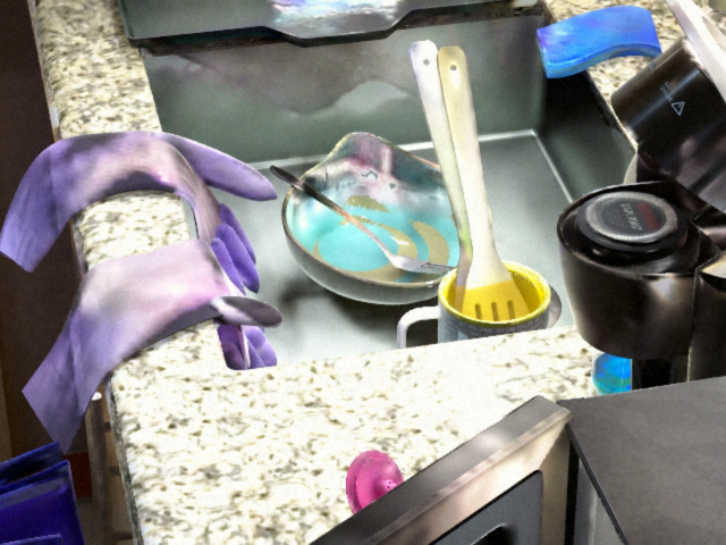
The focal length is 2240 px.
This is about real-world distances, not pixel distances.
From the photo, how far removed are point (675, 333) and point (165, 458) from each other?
0.410 meters

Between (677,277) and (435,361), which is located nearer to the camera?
(677,277)

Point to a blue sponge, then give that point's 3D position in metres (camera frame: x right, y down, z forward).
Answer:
(598,40), at (0.210, -0.207, 1.999)

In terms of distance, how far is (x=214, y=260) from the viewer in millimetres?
1737

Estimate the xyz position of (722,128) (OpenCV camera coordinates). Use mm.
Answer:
(197, -79, 1225)

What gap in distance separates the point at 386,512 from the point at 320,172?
95.8cm

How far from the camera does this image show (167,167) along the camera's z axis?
183.7 cm

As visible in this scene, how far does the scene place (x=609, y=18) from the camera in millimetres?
2031

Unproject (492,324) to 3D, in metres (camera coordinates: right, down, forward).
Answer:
(0.103, 0.041, 1.776)

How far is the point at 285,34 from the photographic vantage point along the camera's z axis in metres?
2.018

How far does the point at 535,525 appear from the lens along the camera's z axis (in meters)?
1.134

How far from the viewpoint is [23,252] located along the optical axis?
6.010ft

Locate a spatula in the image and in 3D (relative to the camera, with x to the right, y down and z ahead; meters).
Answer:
(440, 145), at (0.064, -0.105, 1.854)

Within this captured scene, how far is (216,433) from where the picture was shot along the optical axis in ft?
5.138

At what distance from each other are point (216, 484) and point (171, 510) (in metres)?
0.039

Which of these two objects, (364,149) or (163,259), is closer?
(163,259)

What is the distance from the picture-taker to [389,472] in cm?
141.6

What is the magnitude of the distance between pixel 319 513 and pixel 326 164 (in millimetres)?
565

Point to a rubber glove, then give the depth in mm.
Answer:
(72,174), 1835 mm

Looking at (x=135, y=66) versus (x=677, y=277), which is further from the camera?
(x=135, y=66)
